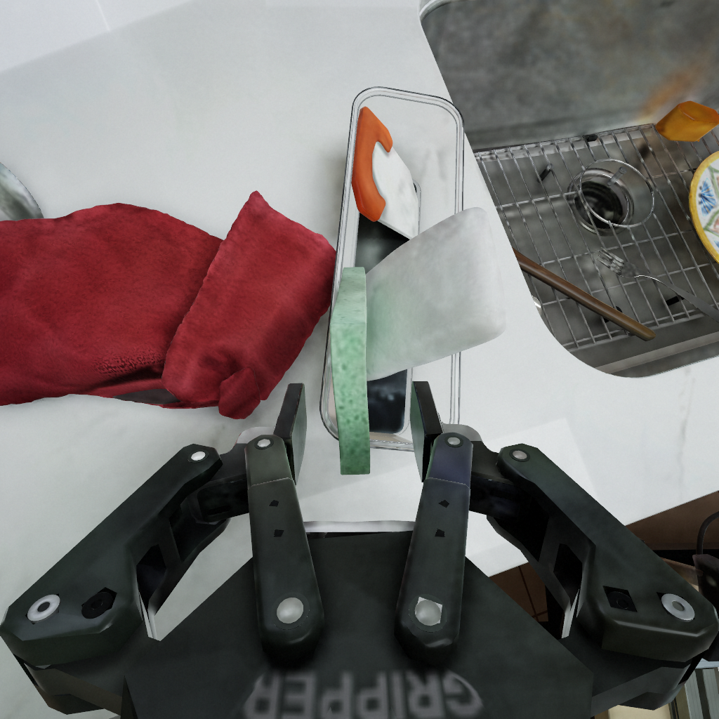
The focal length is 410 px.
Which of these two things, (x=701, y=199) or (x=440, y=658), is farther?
(x=701, y=199)

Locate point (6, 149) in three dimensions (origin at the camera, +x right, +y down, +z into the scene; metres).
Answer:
(-0.249, -0.148, 0.289)

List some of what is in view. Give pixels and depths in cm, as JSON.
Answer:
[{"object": "orange block", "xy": [677, 124], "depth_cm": 63.1}, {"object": "green sponge", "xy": [349, 432], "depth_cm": 16.9}, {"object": "whitish-grey slab", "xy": [451, 293], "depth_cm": 19.8}, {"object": "wooden spoon", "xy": [625, 322], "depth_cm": 54.6}, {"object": "fork", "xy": [628, 268], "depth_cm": 57.9}, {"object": "sink rack", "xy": [550, 168], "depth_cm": 61.8}]

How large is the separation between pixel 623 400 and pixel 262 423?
25.5 centimetres

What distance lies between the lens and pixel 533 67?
0.52 meters

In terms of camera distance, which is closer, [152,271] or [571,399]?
[152,271]

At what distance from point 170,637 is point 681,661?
0.320 feet

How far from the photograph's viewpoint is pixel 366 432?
6.65 inches

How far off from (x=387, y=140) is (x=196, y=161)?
0.467 feet

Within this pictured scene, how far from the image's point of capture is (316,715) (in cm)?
6.6

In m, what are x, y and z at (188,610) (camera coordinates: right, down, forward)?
(-0.096, 0.141, 0.231)

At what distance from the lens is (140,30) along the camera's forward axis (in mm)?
329

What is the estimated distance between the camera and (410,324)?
21.8 centimetres

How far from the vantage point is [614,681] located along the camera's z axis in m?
0.08

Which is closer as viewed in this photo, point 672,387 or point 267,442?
point 267,442

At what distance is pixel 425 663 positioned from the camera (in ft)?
0.24

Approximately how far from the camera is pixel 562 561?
0.349ft

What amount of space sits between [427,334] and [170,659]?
0.16 m
